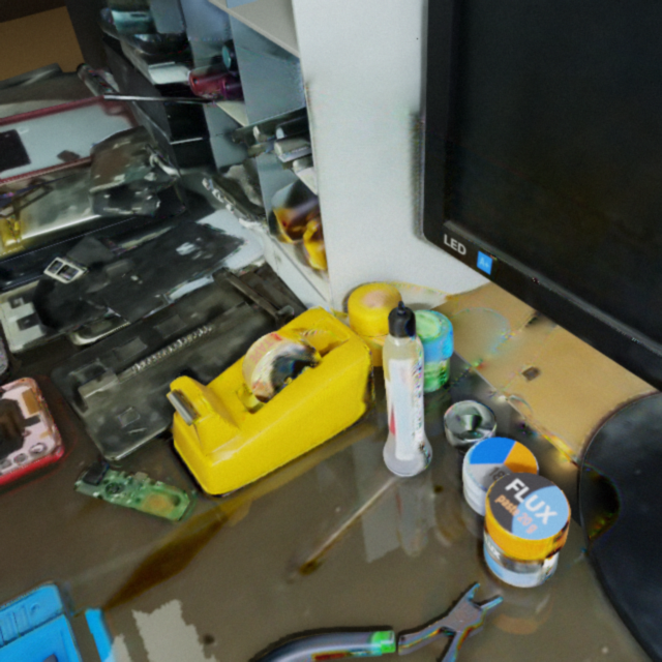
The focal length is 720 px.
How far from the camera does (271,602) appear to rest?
315 millimetres

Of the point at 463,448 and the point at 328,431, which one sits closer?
the point at 463,448

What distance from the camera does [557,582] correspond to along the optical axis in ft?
1.009

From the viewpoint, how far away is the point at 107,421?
0.394 meters

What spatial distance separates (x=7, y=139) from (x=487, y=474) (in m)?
0.456

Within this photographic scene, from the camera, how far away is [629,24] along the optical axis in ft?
0.778

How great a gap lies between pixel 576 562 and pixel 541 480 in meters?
0.045

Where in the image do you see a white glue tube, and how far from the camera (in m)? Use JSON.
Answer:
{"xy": [399, 385], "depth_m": 0.319}

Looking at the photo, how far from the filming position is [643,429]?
350 mm

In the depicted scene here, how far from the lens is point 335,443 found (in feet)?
1.236

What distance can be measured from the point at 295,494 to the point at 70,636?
116mm

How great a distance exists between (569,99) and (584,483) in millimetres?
171

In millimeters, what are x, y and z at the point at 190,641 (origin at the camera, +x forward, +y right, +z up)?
(305, -59, -131)

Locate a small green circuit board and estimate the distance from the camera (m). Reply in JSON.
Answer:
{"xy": [164, 506], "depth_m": 0.355}

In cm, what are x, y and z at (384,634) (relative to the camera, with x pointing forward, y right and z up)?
(28.8, 2.1, -12.1)

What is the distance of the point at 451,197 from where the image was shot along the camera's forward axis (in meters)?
0.352

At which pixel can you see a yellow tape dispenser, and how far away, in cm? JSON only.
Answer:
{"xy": [302, 418], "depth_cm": 36.7}

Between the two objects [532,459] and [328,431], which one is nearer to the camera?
[532,459]

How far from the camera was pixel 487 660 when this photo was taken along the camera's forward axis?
0.287 m

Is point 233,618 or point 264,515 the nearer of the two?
point 233,618
